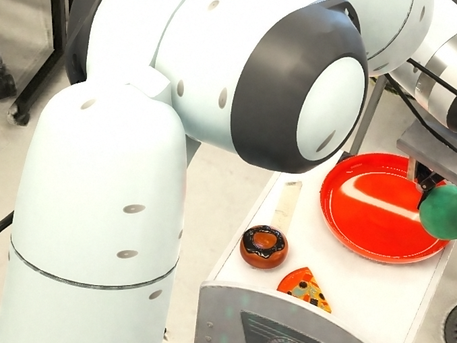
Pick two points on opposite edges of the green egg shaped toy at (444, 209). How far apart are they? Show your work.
Actual span ≈ 6.6 cm
Opposite edges: (444, 185), (444, 239)
Apparent span = 239 − 185 = 54 px
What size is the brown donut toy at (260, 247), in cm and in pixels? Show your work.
Actual span ≈ 6.0 cm
Opposite edges: (239, 247), (288, 247)
Apparent span = 288 − 239 = 49 px
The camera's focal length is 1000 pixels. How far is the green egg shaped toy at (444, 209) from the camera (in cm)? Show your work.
Depth = focal length × actual span ÷ apparent span = 1000 × 6.6 ÷ 54 = 122.2 cm
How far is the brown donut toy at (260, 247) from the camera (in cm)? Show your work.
Depth = focal length × actual span ÷ apparent span = 1000 × 6.0 ÷ 49 = 122.4 cm
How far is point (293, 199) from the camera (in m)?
1.322
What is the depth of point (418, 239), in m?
1.290
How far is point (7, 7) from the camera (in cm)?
283.5
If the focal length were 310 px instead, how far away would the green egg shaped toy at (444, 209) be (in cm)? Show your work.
Depth = focal length × actual span ÷ apparent span = 310 × 6.6 ÷ 54 = 37.9 cm
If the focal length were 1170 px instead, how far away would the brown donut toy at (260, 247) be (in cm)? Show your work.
Depth = focal length × actual span ÷ apparent span = 1170 × 6.0 ÷ 49 = 143.3 cm
